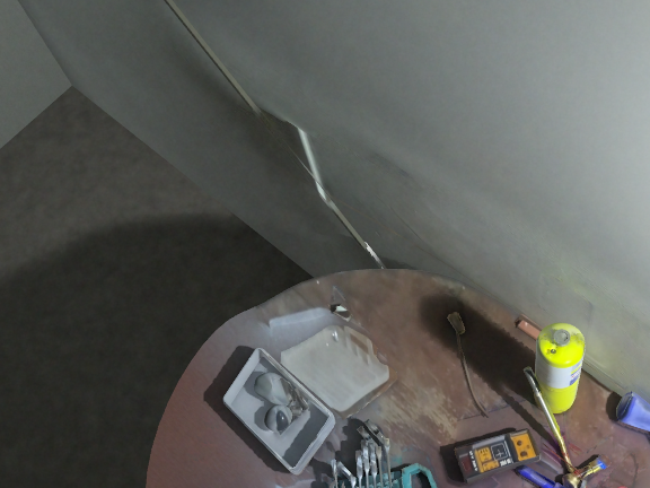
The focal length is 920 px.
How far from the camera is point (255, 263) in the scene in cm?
268.3

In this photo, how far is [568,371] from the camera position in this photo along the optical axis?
4.561ft

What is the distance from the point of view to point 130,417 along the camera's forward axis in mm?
2527

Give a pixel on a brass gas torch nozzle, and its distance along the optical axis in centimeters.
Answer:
(600, 462), 149.4 centimeters

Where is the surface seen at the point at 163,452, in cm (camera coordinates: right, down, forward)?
(-29.4, 37.8, 167.1)

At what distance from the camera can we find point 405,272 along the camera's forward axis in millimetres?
1751

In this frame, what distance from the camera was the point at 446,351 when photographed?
65.40 inches

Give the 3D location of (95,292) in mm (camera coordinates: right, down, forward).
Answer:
(-684, 143, 2740)

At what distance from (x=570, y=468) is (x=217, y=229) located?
1.51 metres

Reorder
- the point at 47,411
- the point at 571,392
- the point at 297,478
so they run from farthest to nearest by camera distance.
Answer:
the point at 47,411 → the point at 297,478 → the point at 571,392

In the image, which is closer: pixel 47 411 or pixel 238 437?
pixel 238 437

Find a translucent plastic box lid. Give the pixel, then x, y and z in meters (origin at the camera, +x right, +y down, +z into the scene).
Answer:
(339, 364), at (0.026, 0.218, 1.669)

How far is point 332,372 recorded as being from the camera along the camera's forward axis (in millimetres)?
1661

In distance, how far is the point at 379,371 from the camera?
1657mm

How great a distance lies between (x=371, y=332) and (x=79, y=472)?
1.17 m

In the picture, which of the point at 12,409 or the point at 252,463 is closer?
the point at 252,463

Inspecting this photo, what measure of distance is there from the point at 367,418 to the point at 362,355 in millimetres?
116

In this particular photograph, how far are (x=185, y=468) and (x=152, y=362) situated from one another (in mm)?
976

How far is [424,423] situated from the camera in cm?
160.7
